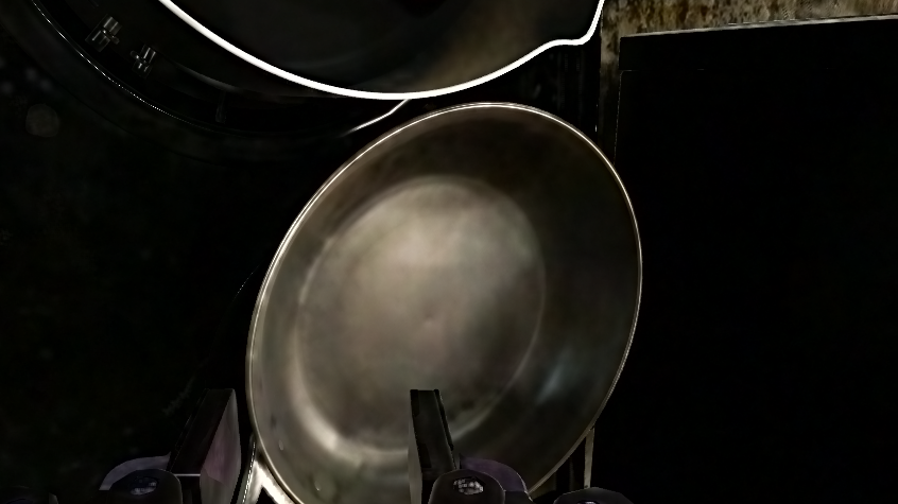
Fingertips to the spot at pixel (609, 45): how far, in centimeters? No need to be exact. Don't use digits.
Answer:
Thirty-seven centimetres.
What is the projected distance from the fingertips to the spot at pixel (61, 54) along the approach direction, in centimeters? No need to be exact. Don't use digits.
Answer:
Twelve centimetres.
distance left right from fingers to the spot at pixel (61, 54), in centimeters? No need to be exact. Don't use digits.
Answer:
Left ten centimetres.
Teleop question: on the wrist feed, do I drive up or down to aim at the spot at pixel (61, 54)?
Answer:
Up.
